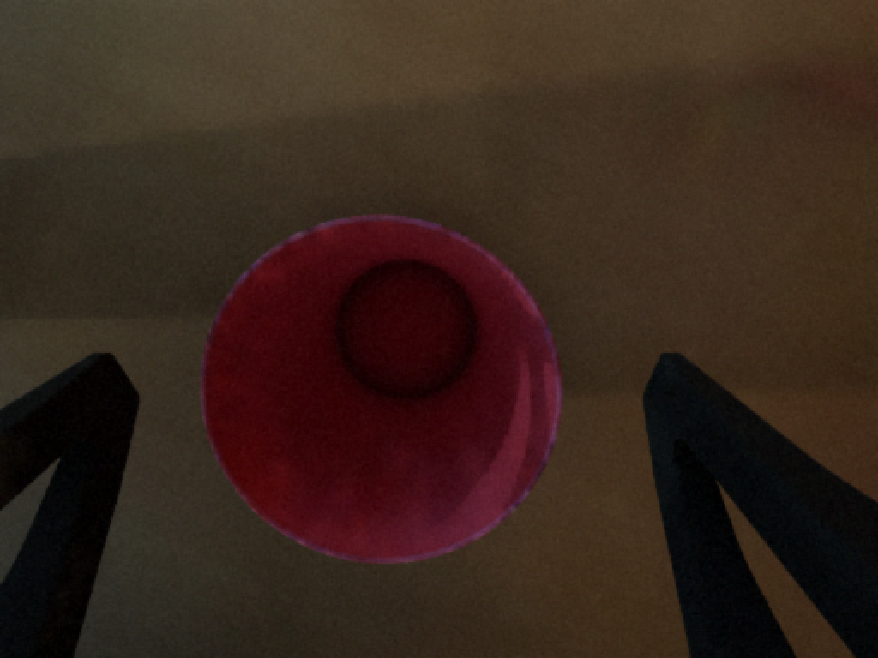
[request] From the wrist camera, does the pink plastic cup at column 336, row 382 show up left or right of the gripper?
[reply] Hmm, left.
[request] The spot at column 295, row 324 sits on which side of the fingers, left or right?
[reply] Looks like left.
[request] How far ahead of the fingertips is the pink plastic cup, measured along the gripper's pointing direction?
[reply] Still 5 centimeters.
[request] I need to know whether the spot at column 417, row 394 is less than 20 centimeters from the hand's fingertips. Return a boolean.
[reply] True
